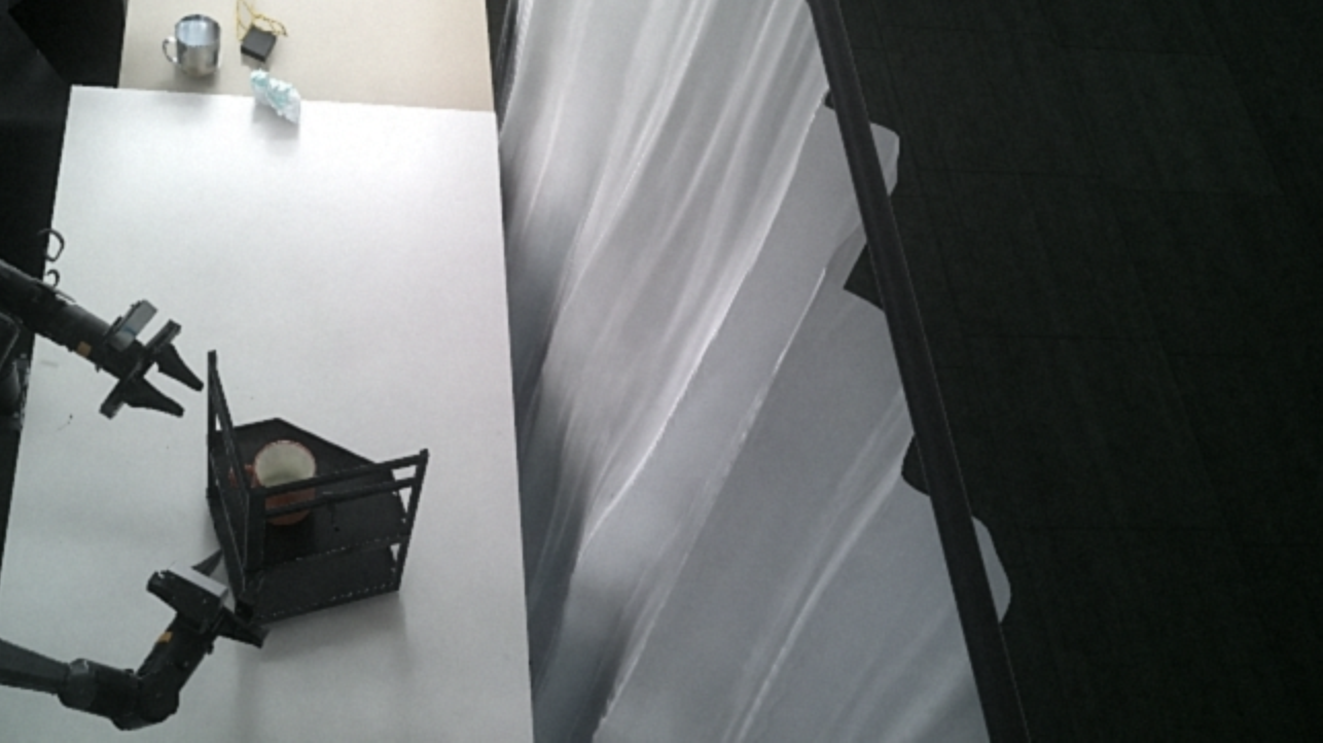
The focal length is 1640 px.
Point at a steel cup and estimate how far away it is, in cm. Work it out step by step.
Location: (194, 52)
Opposite edges: (191, 14), (191, 75)
Size in pixels = 75 − 14 = 61 px
Real size ≈ 10.7 cm
Distance = focal length × real size ÷ size in pixels = 1640 × 10.7 ÷ 61 = 287.7 cm
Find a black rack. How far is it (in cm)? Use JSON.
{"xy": [334, 564], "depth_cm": 237.0}
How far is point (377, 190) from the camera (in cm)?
280.5
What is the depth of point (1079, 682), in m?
3.315
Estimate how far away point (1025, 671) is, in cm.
331.0
